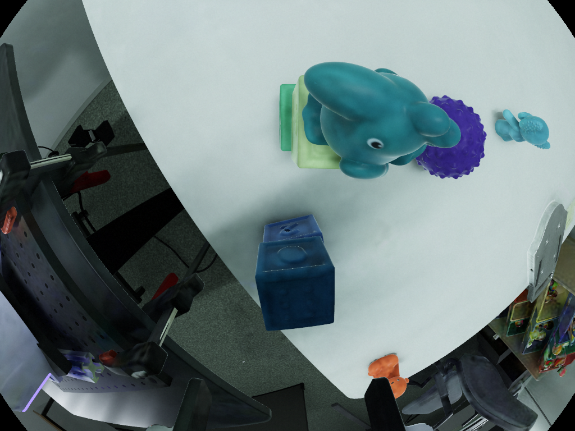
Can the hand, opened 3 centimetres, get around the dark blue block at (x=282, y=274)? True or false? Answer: False.
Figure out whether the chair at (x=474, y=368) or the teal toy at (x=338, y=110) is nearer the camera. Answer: The teal toy.
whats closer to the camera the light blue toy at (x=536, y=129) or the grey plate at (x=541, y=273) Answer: The light blue toy.
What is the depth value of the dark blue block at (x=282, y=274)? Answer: 15.0 centimetres.
